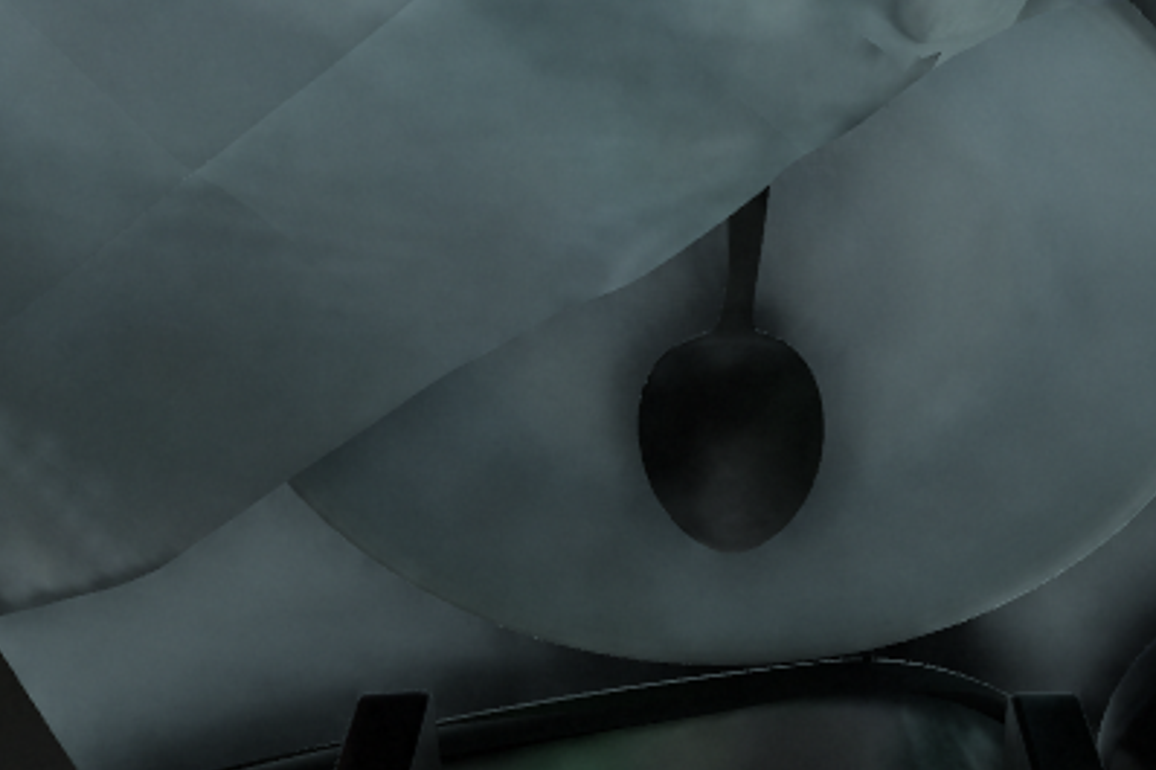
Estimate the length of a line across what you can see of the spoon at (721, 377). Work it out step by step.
Physical size ~ 3.1 cm
Endpoints: (639, 398), (804, 357)
Size in pixels = sqrt((804 - 639)**2 + (398 - 357)**2) = 170 px
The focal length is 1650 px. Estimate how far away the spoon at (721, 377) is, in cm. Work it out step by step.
Depth = focal length * physical size / size in pixels = 1650 * 3.1 / 170 = 30.1 cm
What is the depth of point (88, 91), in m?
0.232
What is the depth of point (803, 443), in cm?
30.2
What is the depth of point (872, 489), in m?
0.314
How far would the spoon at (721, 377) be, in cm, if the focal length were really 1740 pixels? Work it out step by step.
Depth = focal length * physical size / size in pixels = 1740 * 3.1 / 170 = 31.7 cm
